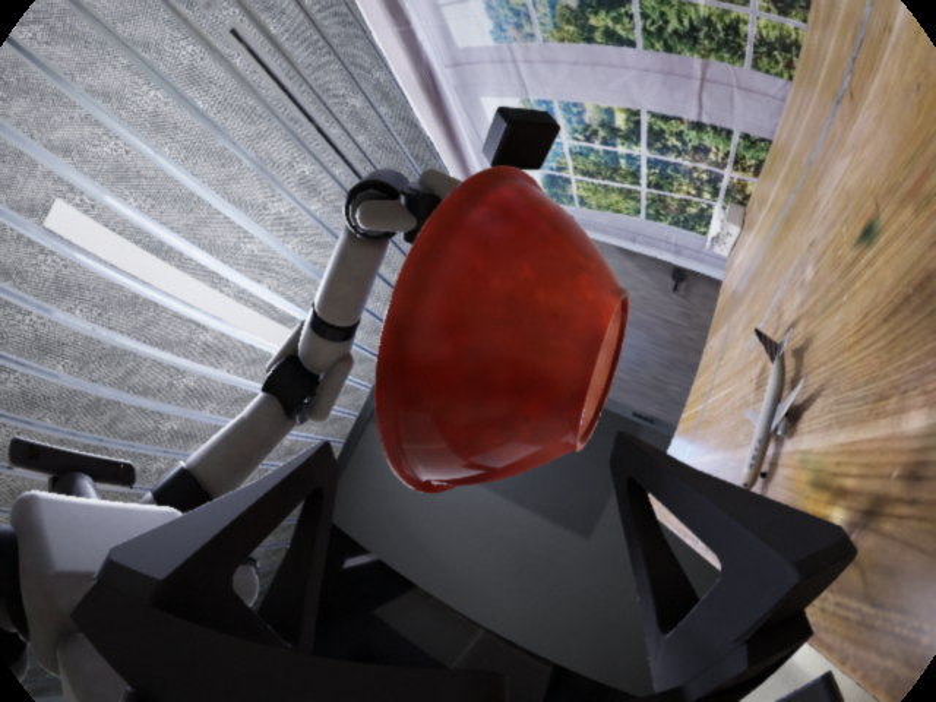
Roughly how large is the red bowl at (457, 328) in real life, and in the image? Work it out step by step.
Physical span ≈ 12.4 cm
Edges: (457, 485), (545, 193)
Apparent span = √((545 - 457)² + (485 - 193)²) = 305 px
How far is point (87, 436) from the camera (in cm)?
89.7
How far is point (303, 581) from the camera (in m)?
0.085
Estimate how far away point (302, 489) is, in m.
0.090
